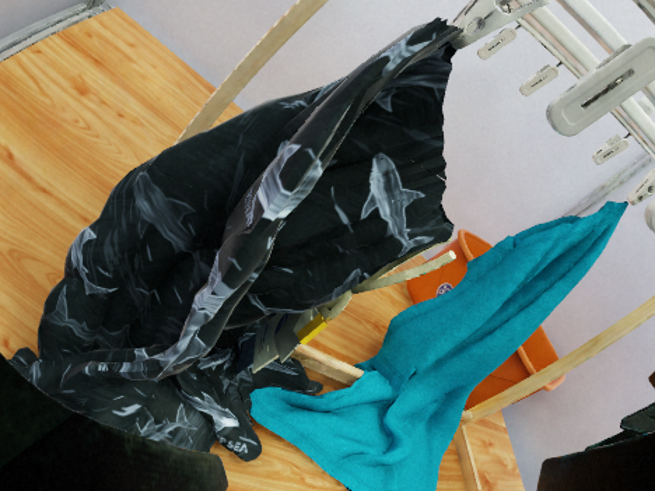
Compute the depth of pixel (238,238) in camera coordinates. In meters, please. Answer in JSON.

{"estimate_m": 0.175}

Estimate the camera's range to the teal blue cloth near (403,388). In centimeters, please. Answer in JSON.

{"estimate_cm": 49.2}

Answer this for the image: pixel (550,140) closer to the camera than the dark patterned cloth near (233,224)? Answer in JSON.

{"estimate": false}

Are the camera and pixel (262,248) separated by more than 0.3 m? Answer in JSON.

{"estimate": false}

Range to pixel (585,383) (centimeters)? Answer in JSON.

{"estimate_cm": 74.6}

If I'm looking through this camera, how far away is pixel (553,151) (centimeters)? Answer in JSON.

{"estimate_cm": 86.2}

